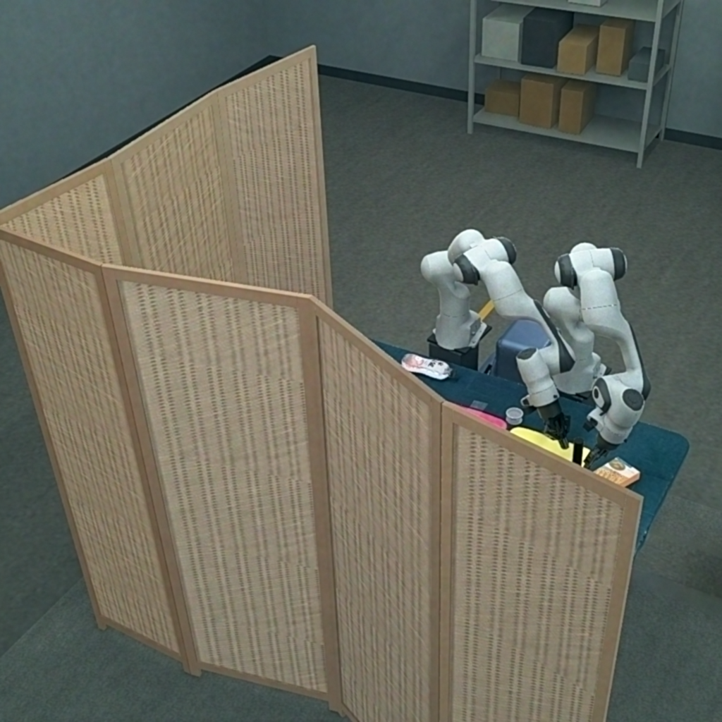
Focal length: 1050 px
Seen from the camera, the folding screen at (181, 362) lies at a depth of 2.83 m.
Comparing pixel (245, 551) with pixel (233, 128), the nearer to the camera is pixel (245, 551).
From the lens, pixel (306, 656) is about 3.45 m away.
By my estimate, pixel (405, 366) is 3.85 m from the camera.
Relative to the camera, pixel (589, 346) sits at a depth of 3.63 m.
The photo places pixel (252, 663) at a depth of 3.57 m.
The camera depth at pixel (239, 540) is 3.20 m.
